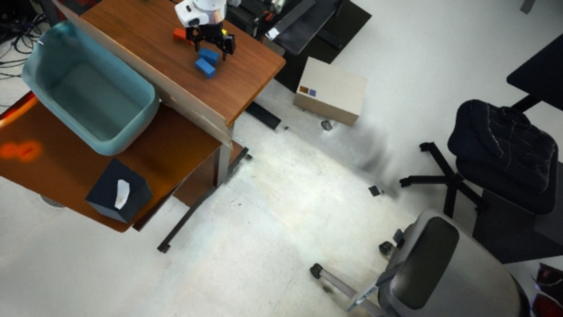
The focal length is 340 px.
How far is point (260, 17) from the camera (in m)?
1.211
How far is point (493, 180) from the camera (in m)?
1.437
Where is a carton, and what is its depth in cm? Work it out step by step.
Pixel: (342, 88)
Edge pixels: (300, 80), (362, 103)
Size in pixels = √((362 - 300)² + (103 - 80)²) = 66 px
Real size ≈ 38.2 cm
Depth = focal length × real size / size in pixels = 340 × 38.2 / 66 = 196.8 cm
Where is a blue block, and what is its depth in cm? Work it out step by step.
Pixel: (208, 54)
Edge pixels: (198, 52), (218, 60)
Size in pixels = √((218 - 198)² + (60 - 52)²) = 22 px
Real size ≈ 6.6 cm
Depth = focal length × real size / size in pixels = 340 × 6.6 / 22 = 102.0 cm
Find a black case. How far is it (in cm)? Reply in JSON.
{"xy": [106, 196], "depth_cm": 85.9}
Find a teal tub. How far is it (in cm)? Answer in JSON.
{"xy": [102, 106], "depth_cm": 109.8}
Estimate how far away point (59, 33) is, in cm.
101.7
